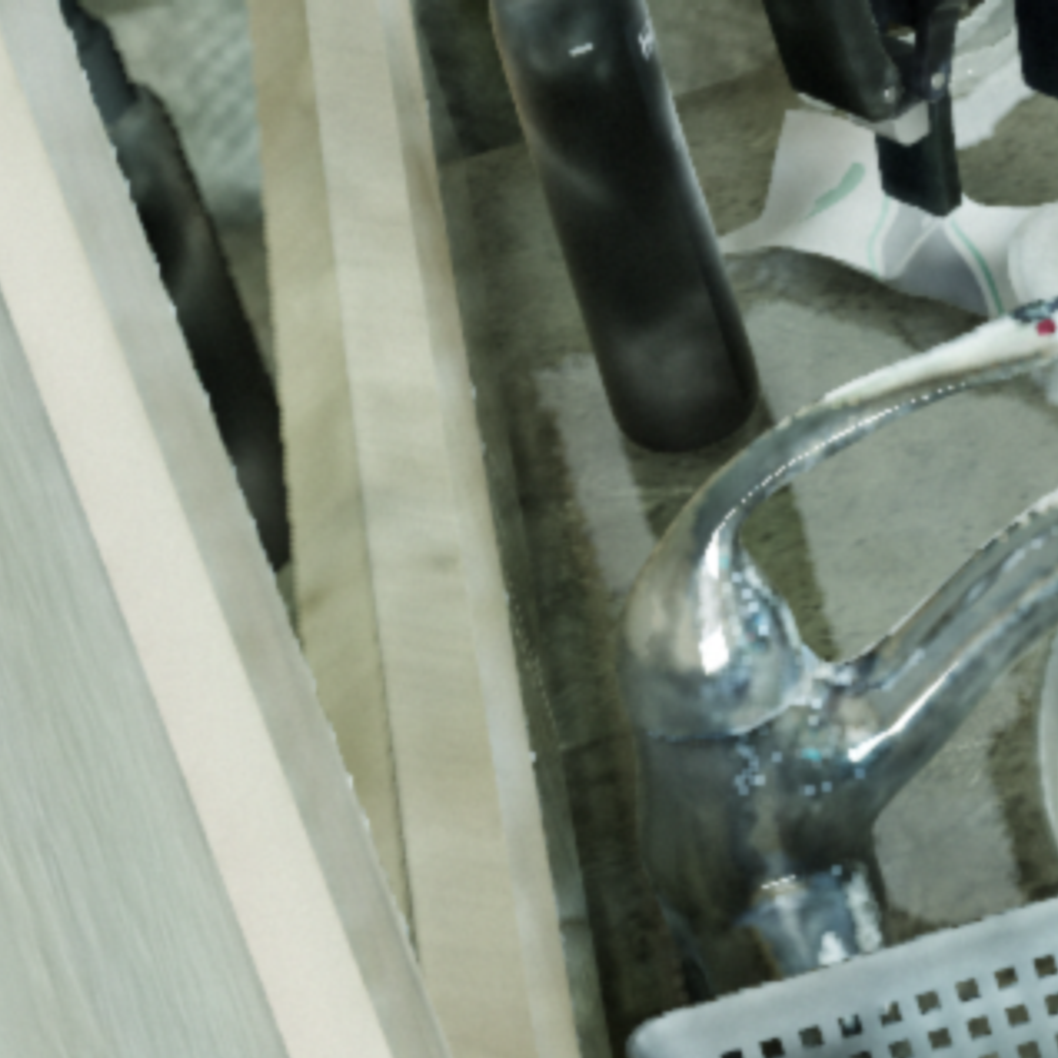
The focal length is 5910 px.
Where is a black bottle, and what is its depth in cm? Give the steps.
Pixel: (600, 141)
Endpoints: (556, 237), (701, 192)
Span in pixels = √((701 − 556)² + (237 − 192)²) = 152 px
True span ≈ 3.9 cm
Distance from the camera = focal length × true span ÷ span in pixels = 5910 × 3.9 ÷ 152 = 151.6 cm
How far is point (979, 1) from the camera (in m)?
1.709
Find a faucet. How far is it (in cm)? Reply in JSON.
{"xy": [763, 893], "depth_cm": 131.1}
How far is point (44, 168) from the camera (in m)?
0.789
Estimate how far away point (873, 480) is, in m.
1.493
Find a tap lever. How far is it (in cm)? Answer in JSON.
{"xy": [720, 663], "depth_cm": 128.7}
